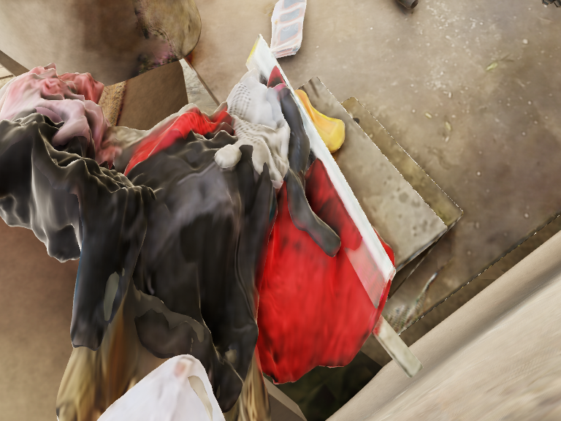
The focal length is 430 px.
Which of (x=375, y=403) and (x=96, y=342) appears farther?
(x=375, y=403)

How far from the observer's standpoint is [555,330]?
0.323 m

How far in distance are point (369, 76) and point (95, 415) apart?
1.742 feet

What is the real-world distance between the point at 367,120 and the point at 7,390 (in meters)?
0.477

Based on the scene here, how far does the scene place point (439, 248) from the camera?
528 mm

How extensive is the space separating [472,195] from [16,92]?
0.515 meters

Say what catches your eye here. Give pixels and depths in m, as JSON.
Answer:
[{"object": "crumpled rag", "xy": [128, 137], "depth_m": 0.409}, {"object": "white work glove", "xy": [251, 118], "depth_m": 0.447}]

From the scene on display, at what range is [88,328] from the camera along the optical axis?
300mm

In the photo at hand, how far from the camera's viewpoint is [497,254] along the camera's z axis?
0.519 metres

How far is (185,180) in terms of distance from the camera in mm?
366

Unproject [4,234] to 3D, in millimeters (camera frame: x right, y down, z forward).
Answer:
(-279, 24, 428)

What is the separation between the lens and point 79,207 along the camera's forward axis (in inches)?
11.41

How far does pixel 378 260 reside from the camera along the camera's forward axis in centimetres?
41.7

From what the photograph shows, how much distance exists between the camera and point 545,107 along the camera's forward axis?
0.577 m

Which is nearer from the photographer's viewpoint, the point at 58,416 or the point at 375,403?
the point at 58,416

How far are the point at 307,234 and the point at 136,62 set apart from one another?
34.7 centimetres

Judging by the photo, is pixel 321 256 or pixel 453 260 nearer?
pixel 321 256

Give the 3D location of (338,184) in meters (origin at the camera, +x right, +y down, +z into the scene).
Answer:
(0.060, -0.027, 0.442)
